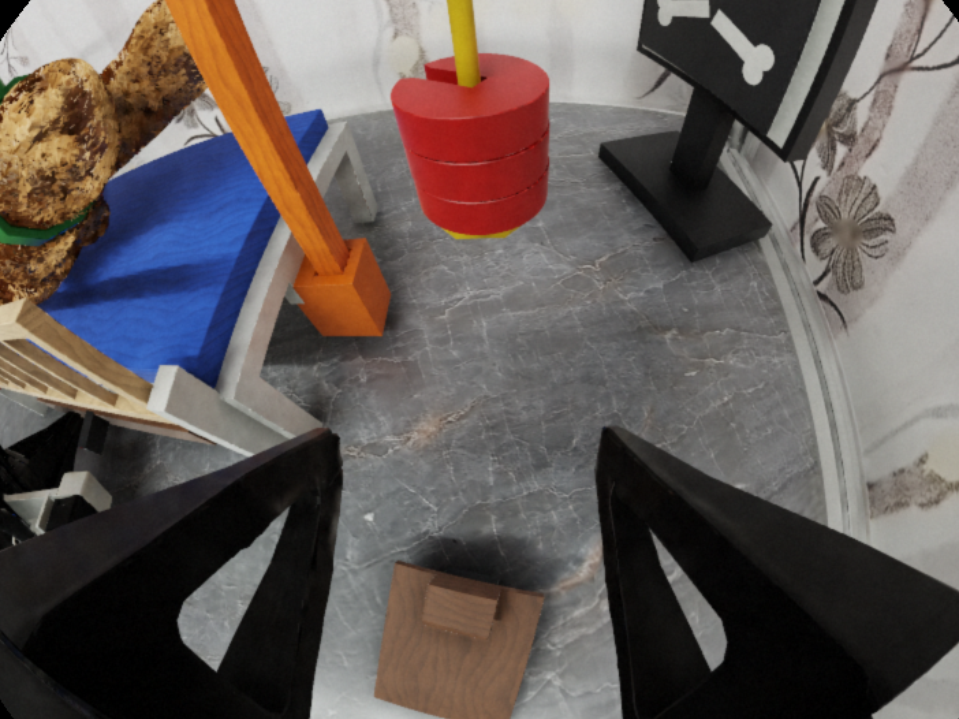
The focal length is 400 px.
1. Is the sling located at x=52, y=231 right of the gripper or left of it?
left
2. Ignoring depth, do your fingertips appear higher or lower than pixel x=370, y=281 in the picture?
lower
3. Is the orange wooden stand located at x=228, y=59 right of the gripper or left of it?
left
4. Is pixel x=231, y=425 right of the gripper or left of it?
left
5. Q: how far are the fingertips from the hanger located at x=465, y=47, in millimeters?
101 mm
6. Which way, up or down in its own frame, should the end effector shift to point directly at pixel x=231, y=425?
down
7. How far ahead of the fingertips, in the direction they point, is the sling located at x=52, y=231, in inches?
1.4 in
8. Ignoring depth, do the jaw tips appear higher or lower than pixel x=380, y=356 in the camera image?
lower
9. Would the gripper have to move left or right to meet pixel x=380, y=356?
left
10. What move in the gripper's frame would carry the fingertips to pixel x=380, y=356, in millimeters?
60 mm to the left, 45 mm down, 148 mm forward
